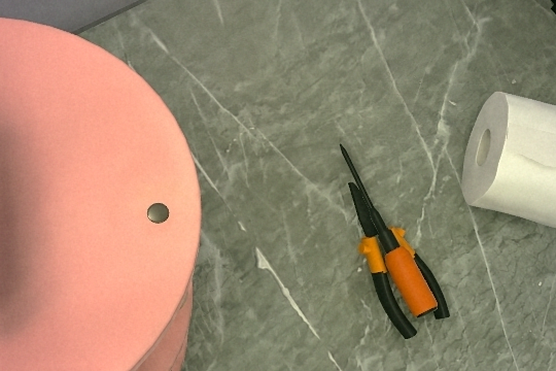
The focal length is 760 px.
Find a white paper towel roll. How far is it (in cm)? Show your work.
Pixel: (550, 153)
Edges: (523, 218), (553, 105)
Span in pixels = sqrt((553 - 523)^2 + (218 - 105)^2) = 117 px
Actual span: about 10.7 cm
Depth = focal length * actual span / span in pixels = 760 * 10.7 / 117 = 69.5 cm
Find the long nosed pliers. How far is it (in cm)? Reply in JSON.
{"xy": [376, 270], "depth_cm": 69.3}
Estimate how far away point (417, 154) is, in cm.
75.5
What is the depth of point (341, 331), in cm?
68.1
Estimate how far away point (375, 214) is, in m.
0.696
